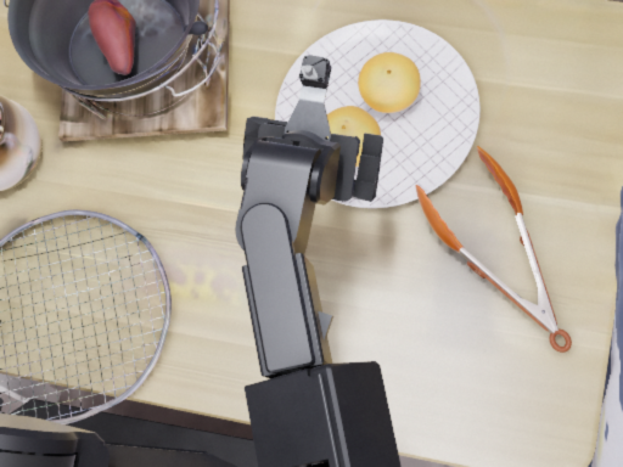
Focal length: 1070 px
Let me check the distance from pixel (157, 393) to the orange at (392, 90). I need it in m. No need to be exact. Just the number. 0.5
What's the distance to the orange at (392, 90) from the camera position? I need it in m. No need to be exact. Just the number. 1.3
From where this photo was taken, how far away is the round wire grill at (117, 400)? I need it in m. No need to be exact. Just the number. 1.2
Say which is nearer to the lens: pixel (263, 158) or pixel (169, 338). pixel (263, 158)
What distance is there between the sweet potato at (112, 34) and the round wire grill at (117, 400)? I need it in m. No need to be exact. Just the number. 0.4
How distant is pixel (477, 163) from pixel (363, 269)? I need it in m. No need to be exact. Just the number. 0.2
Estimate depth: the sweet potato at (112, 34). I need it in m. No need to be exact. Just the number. 1.3
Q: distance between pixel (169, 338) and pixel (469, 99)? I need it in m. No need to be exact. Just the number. 0.5
